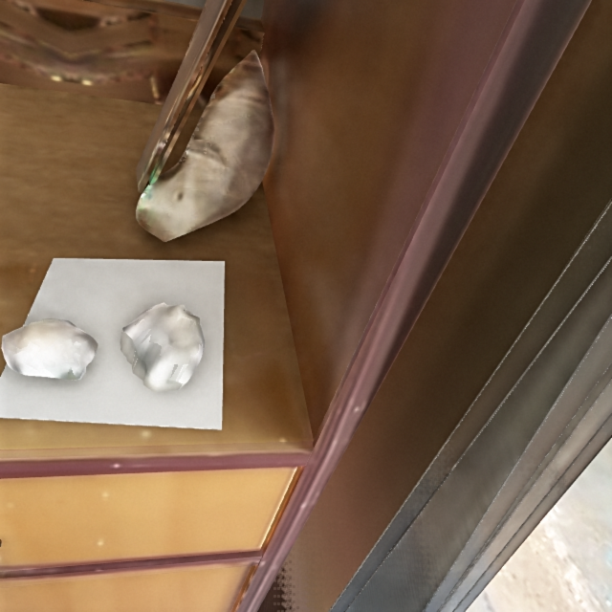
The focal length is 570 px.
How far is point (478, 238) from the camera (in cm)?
28.3
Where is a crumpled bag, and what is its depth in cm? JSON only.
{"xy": [186, 201], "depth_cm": 40.9}
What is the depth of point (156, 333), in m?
0.337
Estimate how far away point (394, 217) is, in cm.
24.8
